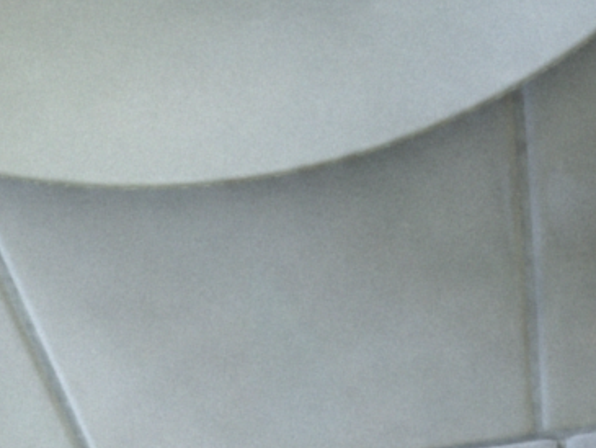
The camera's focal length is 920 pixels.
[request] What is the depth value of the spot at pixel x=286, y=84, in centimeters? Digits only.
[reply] 15.0
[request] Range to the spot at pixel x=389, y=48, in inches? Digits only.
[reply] 5.8
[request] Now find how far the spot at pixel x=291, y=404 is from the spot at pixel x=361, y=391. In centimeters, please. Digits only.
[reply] 1.7
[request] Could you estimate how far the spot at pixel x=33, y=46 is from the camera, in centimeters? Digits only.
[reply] 15.0
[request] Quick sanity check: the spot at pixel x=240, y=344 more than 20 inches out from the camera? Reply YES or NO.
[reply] NO
